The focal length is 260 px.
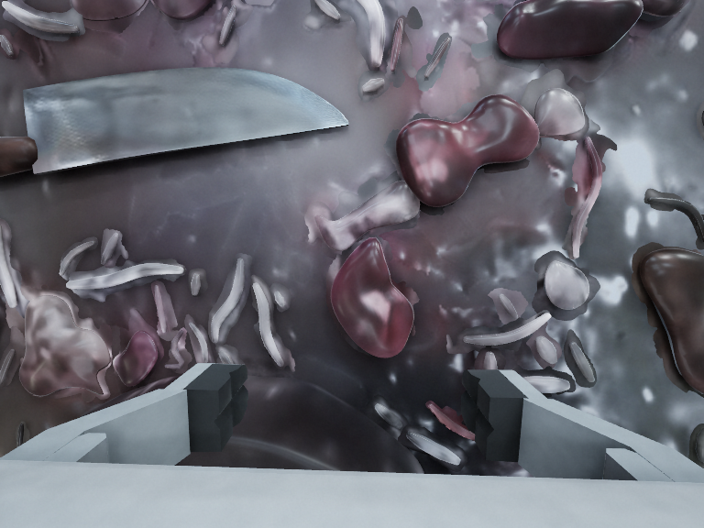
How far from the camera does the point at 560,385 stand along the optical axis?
0.170 meters

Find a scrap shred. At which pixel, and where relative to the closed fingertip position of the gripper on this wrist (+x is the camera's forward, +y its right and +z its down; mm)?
[592, 147], offset (70, 144, -111)

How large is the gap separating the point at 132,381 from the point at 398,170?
0.231 meters

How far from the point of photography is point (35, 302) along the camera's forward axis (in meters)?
0.181

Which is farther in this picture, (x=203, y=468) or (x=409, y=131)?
(x=409, y=131)

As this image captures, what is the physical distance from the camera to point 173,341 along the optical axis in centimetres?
17.9

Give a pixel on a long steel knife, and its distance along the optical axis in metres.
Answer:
(171, 125), 0.161 metres

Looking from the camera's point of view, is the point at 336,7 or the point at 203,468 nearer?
the point at 203,468

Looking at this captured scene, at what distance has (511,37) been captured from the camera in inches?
5.79

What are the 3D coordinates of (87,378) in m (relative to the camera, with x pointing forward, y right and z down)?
(0.185, -0.189, 0.081)

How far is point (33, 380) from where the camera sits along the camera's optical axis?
18.2 cm

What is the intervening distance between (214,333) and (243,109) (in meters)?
0.146

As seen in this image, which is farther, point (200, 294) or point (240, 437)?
point (200, 294)

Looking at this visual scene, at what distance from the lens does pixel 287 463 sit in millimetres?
123

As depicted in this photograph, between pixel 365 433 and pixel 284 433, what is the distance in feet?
0.190

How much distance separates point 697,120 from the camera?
0.510 ft

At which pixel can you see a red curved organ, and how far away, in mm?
(368, 311), 161 mm

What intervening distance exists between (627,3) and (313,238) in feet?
0.699

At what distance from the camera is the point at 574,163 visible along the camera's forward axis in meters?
0.160

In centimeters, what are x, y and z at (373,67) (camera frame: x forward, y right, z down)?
(15.8, 1.3, -12.0)
